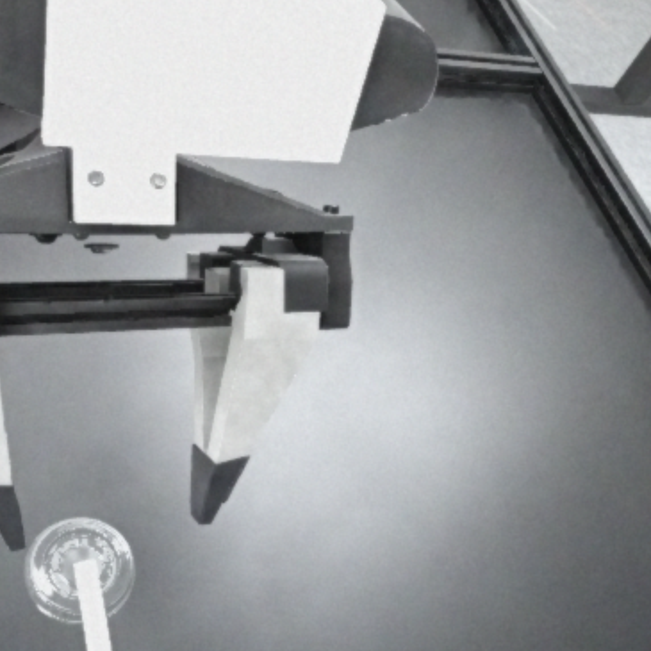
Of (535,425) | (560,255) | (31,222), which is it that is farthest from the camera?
(560,255)

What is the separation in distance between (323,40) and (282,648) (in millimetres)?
273

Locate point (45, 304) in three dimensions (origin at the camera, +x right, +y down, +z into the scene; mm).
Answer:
(-77, -6, 218)

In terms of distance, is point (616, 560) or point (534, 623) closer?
point (534, 623)

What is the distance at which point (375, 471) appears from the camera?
41.5cm

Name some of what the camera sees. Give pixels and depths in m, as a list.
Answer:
- clear plastic lid (88, 568): 0.328 m

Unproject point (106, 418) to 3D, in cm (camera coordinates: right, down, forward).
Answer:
(-10.6, 4.5, 38.0)

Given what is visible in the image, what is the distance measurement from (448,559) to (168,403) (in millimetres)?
160

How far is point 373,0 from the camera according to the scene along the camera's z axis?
0.478 ft

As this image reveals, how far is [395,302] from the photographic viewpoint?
1.625 feet

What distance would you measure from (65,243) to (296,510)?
19.4 cm

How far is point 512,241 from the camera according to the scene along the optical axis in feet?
1.867

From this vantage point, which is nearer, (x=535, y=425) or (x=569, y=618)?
(x=569, y=618)

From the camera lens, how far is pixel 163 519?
0.358 metres

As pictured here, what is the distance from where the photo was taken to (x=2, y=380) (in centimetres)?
37.4

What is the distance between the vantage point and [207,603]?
1.118ft

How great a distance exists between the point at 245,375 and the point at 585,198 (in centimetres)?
45.5

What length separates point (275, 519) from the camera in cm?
37.8
